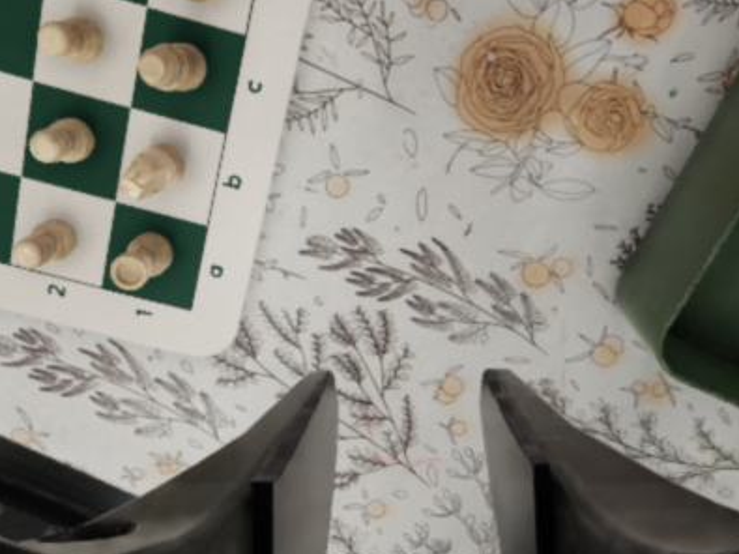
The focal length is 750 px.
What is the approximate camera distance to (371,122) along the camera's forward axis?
0.960 feet

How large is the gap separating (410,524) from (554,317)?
0.385ft

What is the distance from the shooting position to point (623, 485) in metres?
0.083

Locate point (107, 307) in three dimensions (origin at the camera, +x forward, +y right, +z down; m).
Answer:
(0.312, -0.108, 0.013)

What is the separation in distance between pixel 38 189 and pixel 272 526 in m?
0.250

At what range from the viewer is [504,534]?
0.408 ft

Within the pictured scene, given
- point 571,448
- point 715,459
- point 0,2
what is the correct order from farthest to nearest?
point 715,459 > point 0,2 > point 571,448

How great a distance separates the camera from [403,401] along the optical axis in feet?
1.066

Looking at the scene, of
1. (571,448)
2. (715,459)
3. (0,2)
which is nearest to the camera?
(571,448)

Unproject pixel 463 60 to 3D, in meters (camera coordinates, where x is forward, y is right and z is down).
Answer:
(0.286, 0.036, -0.082)

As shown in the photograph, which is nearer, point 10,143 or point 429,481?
point 10,143

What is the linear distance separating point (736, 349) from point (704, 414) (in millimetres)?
33

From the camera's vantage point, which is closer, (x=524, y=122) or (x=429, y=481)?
(x=524, y=122)

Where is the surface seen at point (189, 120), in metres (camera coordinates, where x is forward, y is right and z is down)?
(0.291, -0.069, -0.060)

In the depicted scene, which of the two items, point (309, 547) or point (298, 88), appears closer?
point (309, 547)

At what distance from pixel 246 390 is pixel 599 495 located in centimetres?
25.8

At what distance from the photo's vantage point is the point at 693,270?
24.9cm

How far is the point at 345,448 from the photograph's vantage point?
0.332 metres

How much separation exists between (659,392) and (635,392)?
0.42 inches

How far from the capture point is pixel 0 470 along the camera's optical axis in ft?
1.142

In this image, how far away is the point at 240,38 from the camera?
28.2 cm

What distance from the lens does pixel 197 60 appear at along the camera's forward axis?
0.276 m

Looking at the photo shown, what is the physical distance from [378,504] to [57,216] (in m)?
0.185
